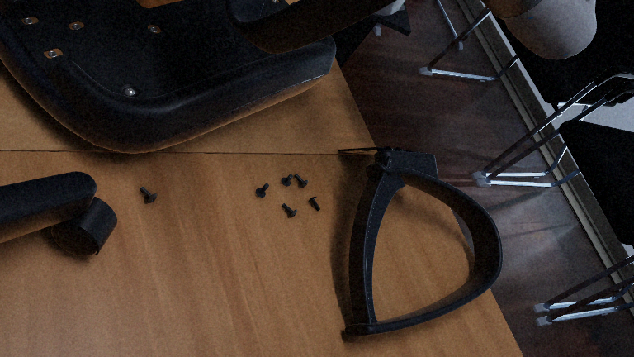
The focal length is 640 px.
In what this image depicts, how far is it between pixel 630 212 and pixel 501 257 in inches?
50.32

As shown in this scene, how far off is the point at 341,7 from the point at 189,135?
271mm

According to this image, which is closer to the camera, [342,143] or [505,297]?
[342,143]

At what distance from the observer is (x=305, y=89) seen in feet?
3.095

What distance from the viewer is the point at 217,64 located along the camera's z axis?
828 millimetres

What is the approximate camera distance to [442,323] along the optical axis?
2.990 feet

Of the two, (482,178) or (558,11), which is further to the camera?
(482,178)

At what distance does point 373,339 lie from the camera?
83.2 centimetres

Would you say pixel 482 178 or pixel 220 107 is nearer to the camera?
pixel 220 107

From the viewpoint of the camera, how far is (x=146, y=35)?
812 millimetres

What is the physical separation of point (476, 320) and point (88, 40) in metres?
0.662

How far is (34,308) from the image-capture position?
24.95 inches

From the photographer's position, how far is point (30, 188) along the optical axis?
0.587m

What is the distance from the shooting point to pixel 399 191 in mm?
1026

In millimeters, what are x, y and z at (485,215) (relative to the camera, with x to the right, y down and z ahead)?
(258, 56, 978)

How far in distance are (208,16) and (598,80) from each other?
1.702m

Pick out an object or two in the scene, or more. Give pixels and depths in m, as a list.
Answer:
- black armrest [369, 219]: 0.836 m

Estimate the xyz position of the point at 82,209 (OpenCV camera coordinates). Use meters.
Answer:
(-0.236, 0.031, 0.644)
